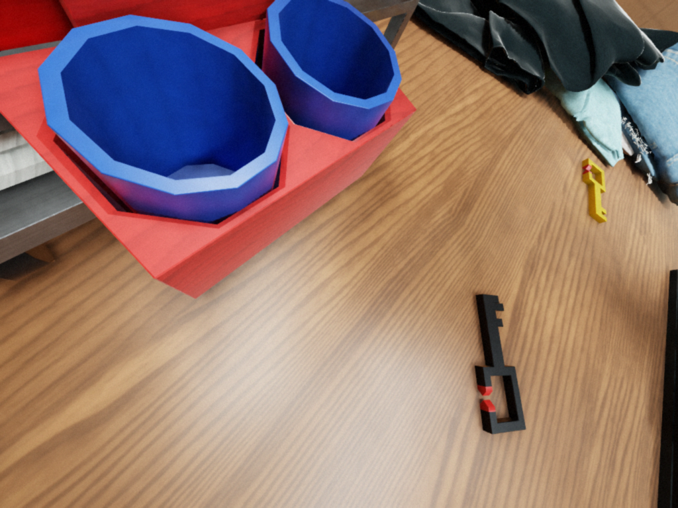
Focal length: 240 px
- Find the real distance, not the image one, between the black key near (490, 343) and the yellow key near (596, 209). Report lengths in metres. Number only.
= 0.261
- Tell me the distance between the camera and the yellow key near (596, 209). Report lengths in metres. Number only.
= 0.290
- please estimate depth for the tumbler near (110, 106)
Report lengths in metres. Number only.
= 0.056
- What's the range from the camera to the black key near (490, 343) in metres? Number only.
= 0.176
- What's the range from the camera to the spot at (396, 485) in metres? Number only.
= 0.134
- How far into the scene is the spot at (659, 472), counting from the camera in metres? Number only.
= 0.209
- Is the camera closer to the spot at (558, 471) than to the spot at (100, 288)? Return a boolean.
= false
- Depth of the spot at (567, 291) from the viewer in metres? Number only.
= 0.237
